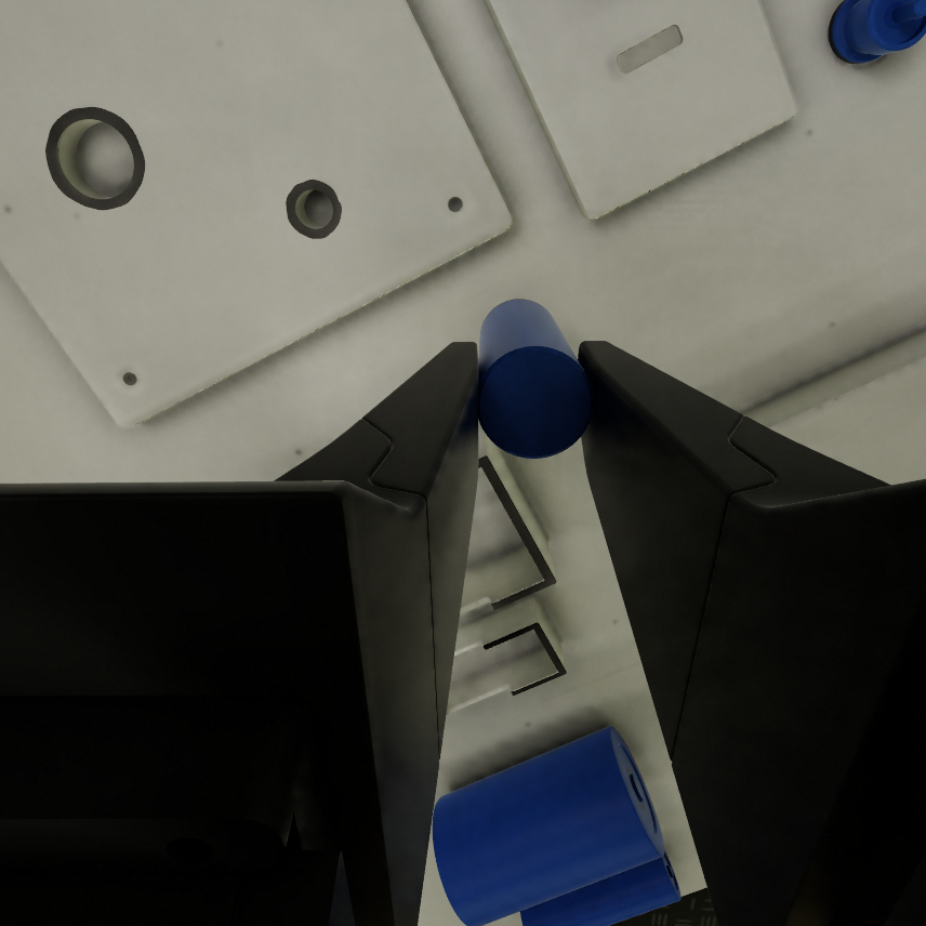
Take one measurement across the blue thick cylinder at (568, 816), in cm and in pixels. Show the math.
Real span ≈ 6.3 cm
Endpoints: (437, 867), (646, 787)
Span in pixels = √((646 − 437)² + (867 − 787)²) = 224 px
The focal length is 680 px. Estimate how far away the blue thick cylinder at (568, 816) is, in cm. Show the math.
Depth = focal length × real span / span in pixels = 680 × 6.3 / 224 = 19.1 cm
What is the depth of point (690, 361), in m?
0.173
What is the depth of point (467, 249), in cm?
15.7
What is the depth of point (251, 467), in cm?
18.2
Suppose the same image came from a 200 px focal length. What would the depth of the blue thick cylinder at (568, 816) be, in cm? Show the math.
Depth = focal length × real span / span in pixels = 200 × 6.3 / 224 = 5.6 cm
